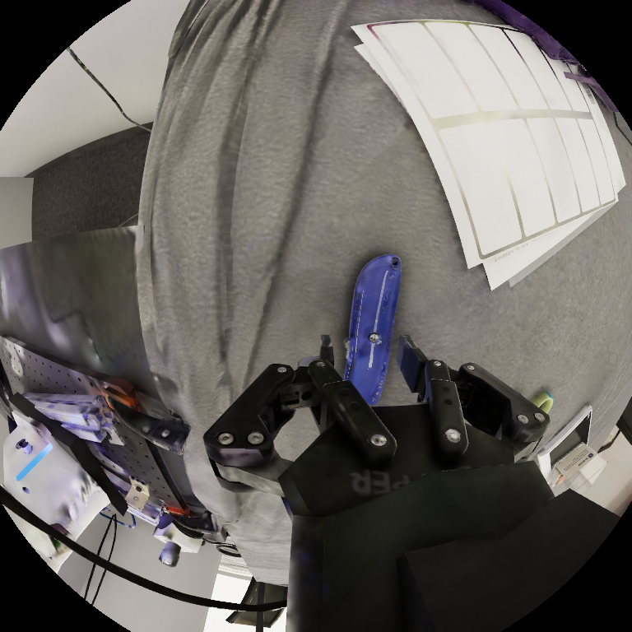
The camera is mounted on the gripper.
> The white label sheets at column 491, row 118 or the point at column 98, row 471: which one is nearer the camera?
The white label sheets at column 491, row 118.
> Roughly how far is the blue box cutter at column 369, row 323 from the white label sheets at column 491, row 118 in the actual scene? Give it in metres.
~0.193 m.
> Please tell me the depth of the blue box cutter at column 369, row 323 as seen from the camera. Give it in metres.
~0.168 m.
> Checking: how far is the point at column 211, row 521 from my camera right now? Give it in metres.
~0.270 m.
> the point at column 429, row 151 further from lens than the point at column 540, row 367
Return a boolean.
False
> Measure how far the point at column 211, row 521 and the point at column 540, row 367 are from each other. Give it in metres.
~0.484 m.
